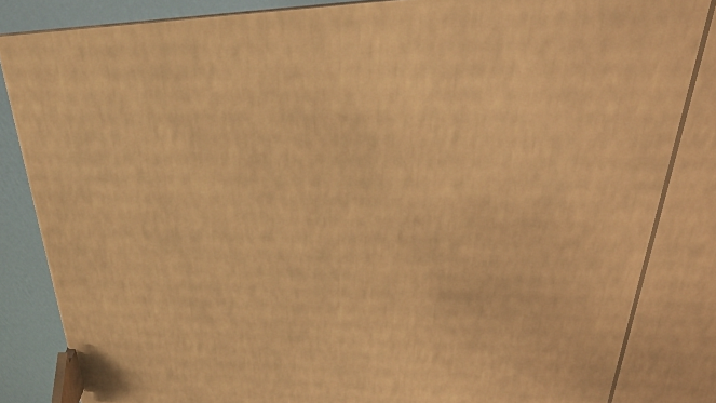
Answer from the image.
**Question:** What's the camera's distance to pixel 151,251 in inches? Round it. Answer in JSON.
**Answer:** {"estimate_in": 7}

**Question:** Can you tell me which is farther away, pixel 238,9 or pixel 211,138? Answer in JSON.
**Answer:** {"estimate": "pixel 238,9"}

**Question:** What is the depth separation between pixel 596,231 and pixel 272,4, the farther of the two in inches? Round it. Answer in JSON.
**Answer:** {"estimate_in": 36}

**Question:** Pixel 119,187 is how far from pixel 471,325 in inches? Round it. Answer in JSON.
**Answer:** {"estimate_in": 4}

